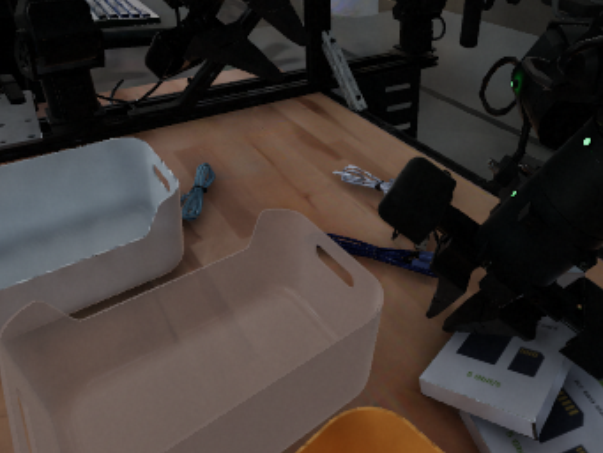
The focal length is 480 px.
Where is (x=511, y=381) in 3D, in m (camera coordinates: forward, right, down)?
(0.306, 0.136, 0.096)

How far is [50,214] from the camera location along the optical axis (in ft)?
1.641

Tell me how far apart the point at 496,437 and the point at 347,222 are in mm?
254

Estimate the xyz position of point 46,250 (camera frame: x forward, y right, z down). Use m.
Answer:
(0.492, -0.229, 0.015)

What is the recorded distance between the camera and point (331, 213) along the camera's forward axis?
51.9 cm

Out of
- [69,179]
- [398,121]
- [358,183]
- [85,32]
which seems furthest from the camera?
[398,121]

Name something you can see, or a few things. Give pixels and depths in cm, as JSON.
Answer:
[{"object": "translucent plastic bin", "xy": [145, 397], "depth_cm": 36.1}, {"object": "white bin", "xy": [76, 255], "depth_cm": 48.3}]

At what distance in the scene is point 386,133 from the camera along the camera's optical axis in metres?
0.665

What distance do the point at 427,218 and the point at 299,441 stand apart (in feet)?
0.530

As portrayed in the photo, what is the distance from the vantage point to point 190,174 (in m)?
0.597

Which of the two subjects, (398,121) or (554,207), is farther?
(398,121)

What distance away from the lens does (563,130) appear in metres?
0.268

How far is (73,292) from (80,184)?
13.5 cm

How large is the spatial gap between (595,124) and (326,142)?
1.450ft

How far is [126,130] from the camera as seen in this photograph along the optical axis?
0.687 meters

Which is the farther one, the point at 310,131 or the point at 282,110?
the point at 282,110

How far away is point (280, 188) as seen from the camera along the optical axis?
1.845ft

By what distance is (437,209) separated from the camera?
0.298 meters
